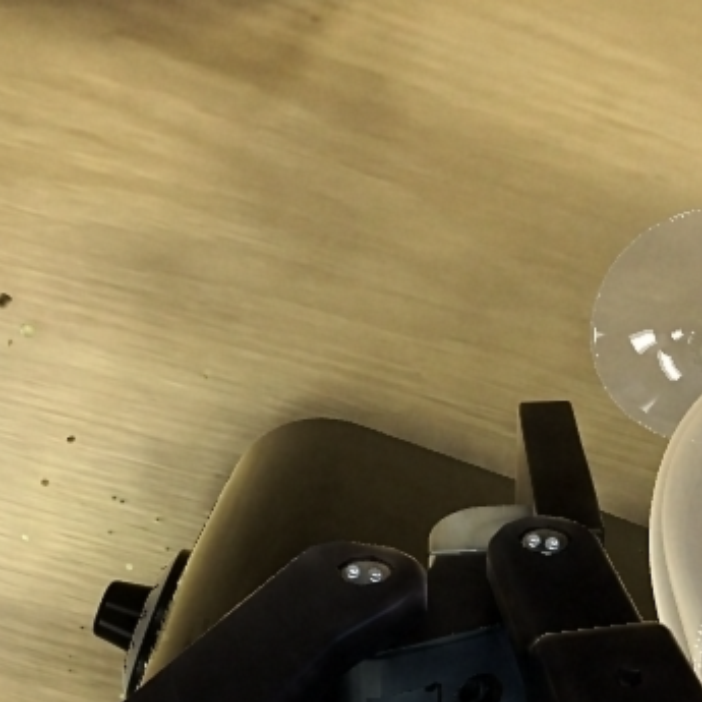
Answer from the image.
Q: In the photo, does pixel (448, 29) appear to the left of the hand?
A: Yes.
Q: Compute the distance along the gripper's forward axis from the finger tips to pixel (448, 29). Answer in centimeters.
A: Approx. 24.0 cm.
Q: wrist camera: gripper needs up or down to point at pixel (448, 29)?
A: Up.
